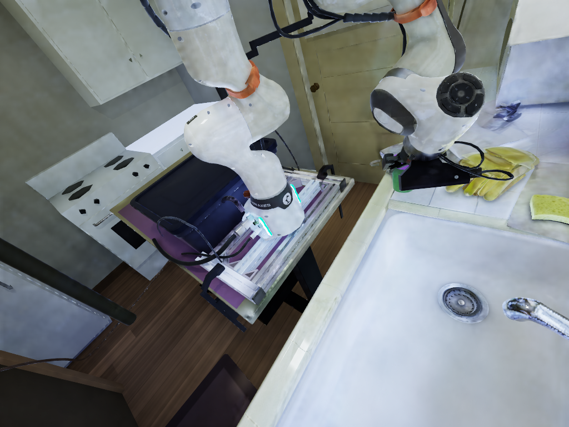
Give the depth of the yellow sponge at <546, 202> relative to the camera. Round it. 56 cm
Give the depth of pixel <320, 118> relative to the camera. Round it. 202 cm
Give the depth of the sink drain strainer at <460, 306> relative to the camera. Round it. 66 cm
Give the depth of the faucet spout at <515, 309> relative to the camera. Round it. 29 cm
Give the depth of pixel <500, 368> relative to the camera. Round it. 53 cm
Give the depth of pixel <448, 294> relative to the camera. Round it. 69 cm
